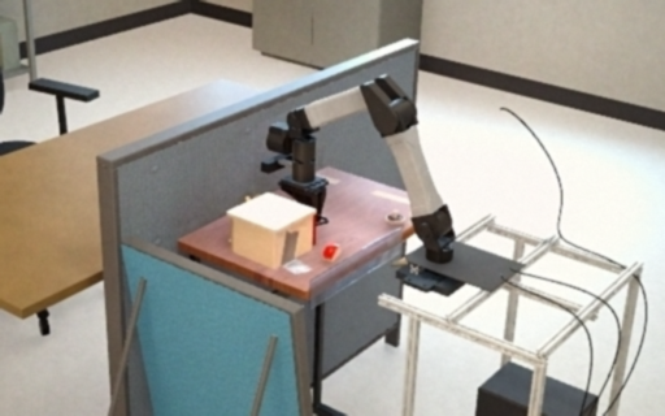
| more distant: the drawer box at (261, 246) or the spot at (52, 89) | The spot at (52, 89). |
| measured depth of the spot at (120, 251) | 2.48 m. |
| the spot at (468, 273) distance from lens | 2.46 m. |
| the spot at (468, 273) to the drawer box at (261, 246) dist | 0.47 m. |
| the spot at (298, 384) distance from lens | 2.31 m. |
